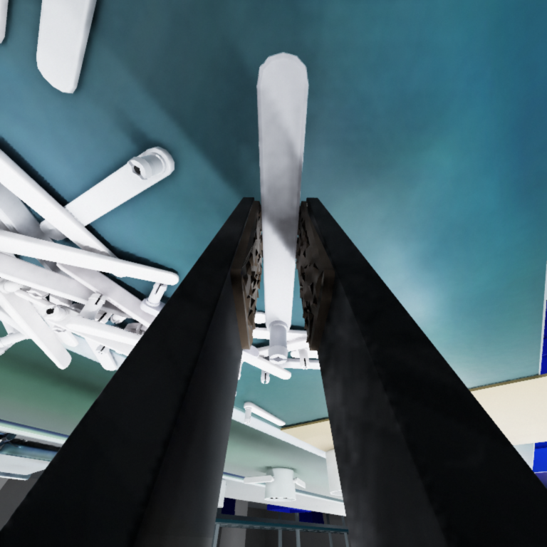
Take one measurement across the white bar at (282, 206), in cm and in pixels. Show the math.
Actual span ≈ 10.1 cm
Edge pixels: (282, 52), (282, 363)
Span in pixels = 363 − 52 = 311 px
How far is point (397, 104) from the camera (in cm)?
9.2
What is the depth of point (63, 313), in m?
0.14
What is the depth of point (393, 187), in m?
0.11
